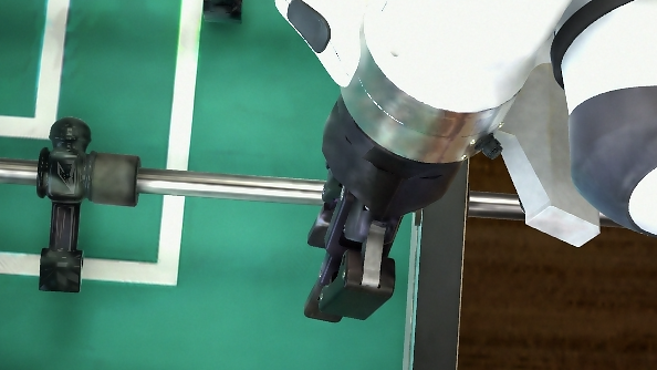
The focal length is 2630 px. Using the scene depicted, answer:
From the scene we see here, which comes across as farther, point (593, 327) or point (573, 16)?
point (593, 327)

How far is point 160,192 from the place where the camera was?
1.598 meters

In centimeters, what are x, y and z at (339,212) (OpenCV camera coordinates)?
(0.6, 1.5, 140.8)

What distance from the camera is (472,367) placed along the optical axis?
2.414 meters

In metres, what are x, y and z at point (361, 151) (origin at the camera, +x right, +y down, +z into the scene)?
(0.017, -0.017, 1.348)

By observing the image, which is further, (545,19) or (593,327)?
(593,327)

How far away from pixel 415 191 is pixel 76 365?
364mm

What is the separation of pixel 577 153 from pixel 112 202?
1.433 ft

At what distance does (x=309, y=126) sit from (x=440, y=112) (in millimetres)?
405

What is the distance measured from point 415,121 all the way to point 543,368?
1.139 metres

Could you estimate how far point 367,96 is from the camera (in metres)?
1.314

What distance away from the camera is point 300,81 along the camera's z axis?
1.704 meters

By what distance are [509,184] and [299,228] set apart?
0.819 metres

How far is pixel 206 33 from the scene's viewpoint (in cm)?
171.3

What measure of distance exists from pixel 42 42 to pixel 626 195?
0.592m

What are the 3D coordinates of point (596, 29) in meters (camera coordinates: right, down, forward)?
(0.128, -0.074, 1.250)

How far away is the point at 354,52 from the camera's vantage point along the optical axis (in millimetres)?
1313

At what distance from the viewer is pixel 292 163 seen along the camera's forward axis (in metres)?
1.686

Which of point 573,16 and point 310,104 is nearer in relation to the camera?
point 573,16

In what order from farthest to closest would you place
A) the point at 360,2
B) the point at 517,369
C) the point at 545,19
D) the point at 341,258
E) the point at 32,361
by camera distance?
the point at 517,369 → the point at 32,361 → the point at 341,258 → the point at 360,2 → the point at 545,19

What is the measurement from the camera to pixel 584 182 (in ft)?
4.077

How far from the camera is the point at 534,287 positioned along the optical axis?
2.438 meters

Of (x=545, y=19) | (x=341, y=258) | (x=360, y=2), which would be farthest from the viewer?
(x=341, y=258)
